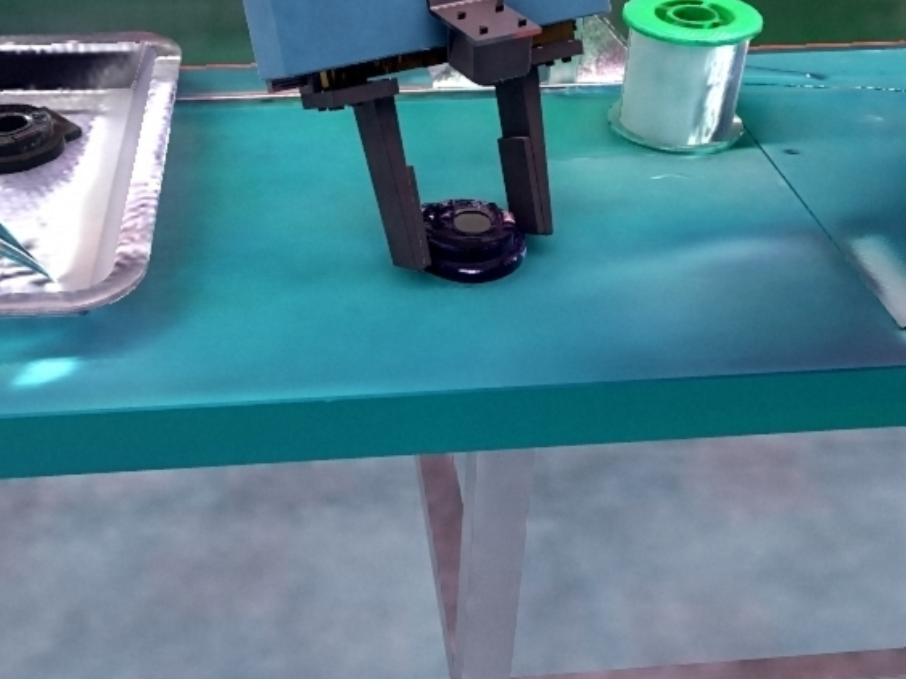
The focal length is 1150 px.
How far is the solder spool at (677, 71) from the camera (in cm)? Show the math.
True size ≈ 5.6 cm
Edge pixels: (624, 63), (741, 81)
Apparent size = √((741 - 624)² + (81 - 63)²) = 118 px
Distance = focal length × true size / apparent size = 1150 × 5.6 / 118 = 54.6 cm
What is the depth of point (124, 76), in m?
0.596
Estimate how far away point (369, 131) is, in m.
0.454
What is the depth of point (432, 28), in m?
0.431
